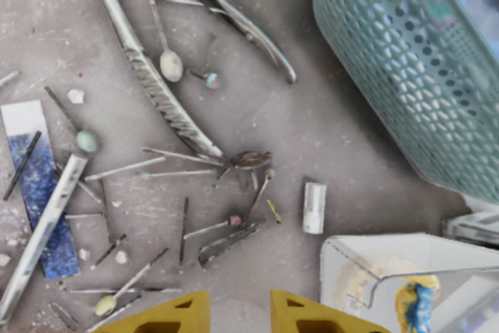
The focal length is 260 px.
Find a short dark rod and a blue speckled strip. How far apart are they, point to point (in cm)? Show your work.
Short dark rod: pixel (27, 155), depth ≈ 14.3 cm
Blue speckled strip: pixel (39, 177), depth ≈ 14.7 cm
Offset in the image plane ≈ 1.3 cm
Depth offset = 14.7 − 14.3 = 0.4 cm
Total distance = √(offset in the image plane² + depth offset²) = √(1.3² + 0.4²) = 1.4 cm
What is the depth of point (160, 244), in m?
0.158
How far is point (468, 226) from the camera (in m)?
0.149
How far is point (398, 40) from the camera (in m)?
0.095
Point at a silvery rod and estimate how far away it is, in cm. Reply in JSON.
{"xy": [63, 198], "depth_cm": 14.1}
